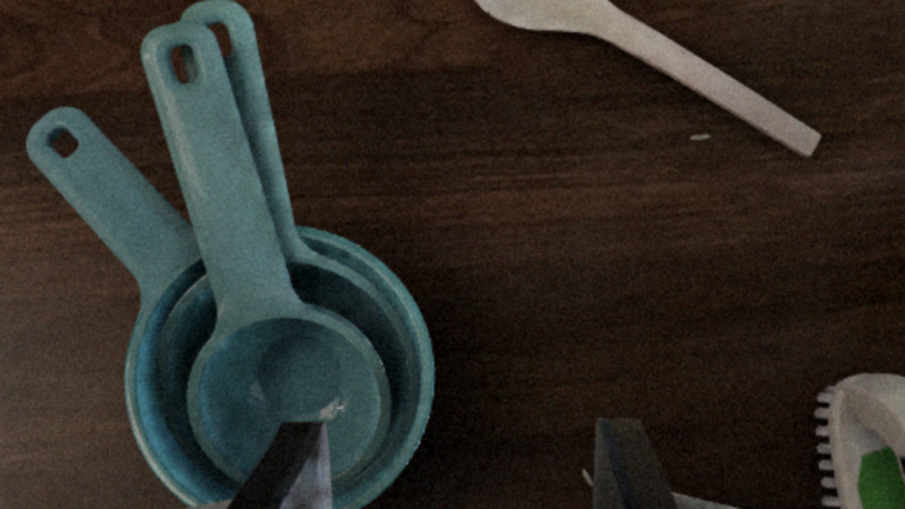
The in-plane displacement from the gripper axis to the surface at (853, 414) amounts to 0.125 metres to the right and 0.042 metres down.
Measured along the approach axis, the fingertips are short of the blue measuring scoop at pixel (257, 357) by 0.155 metres.
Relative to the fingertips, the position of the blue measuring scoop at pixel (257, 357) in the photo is higher.
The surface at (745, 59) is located 0.253 metres from the end effector's fingertips.
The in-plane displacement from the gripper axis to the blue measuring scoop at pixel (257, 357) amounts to 0.074 metres to the left and 0.026 metres down.
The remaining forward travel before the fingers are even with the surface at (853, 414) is 0.143 metres.
